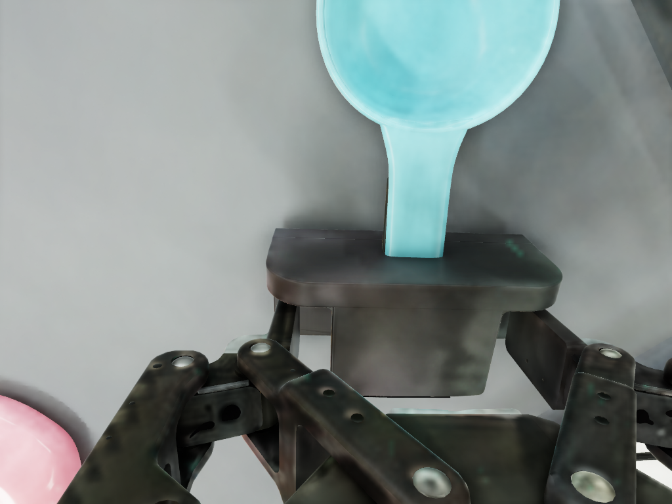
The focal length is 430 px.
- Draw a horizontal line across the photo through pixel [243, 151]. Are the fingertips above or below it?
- Below.
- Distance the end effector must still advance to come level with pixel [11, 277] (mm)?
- 17mm.
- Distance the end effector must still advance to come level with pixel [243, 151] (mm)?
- 17mm.
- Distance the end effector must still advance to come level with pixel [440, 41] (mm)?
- 15mm.
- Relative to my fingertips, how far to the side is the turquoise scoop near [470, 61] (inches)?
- Right by 0.9in.
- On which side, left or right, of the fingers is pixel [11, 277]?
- Left.
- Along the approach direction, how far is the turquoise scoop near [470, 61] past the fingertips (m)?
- 0.012m.
